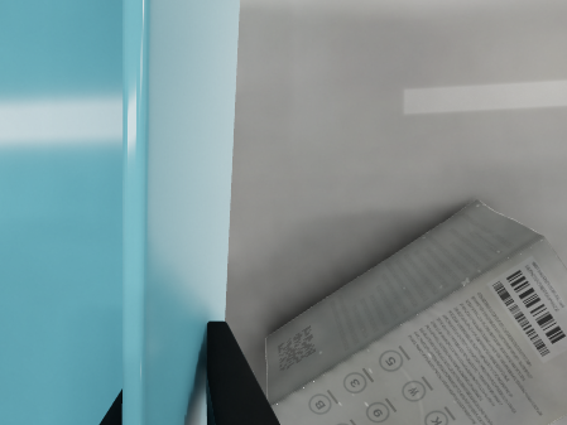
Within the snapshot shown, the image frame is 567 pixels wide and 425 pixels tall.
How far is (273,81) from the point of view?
0.338m

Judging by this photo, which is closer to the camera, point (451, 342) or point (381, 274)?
point (451, 342)

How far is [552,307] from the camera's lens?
0.292 meters

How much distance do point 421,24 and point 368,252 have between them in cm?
14.7

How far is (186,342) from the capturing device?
8.5 cm

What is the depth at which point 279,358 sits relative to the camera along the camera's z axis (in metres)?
0.340

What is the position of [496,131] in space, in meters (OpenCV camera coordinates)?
(0.131, -0.051, 0.353)

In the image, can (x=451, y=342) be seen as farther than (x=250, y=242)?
No

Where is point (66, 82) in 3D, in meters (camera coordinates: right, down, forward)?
(-0.060, -0.036, 0.142)

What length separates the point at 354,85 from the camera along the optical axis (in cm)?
34.1

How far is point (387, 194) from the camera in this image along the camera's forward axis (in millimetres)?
360

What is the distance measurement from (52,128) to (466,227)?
0.853 feet

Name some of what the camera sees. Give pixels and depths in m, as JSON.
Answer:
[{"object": "white box", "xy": [413, 421], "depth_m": 0.305}]

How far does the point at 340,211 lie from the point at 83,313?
226mm

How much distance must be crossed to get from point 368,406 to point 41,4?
0.255 m

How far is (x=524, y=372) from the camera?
30.0 centimetres

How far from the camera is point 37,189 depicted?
150 millimetres
